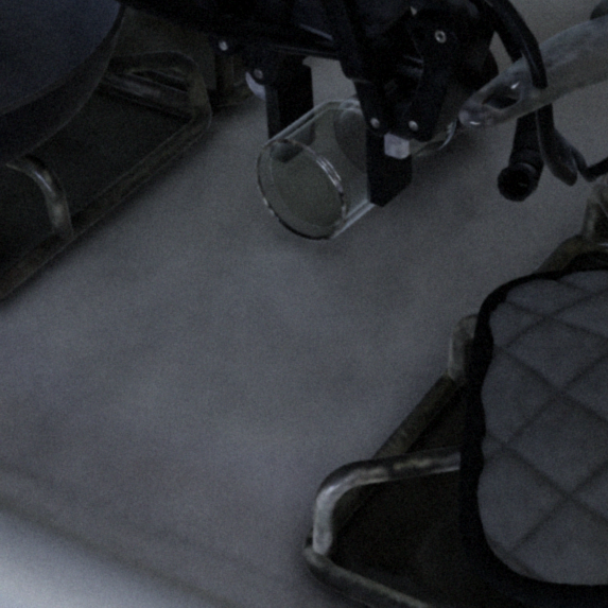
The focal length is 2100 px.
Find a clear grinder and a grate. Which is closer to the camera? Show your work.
Clear grinder: pixel (330, 148), depth ≈ 82.1 cm
Grate: pixel (346, 493), depth ≈ 71.5 cm
Compare the depths: 71.5 < 82.1
Closer: grate
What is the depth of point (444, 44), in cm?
76.2
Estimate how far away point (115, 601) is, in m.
0.668
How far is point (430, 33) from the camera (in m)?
0.762
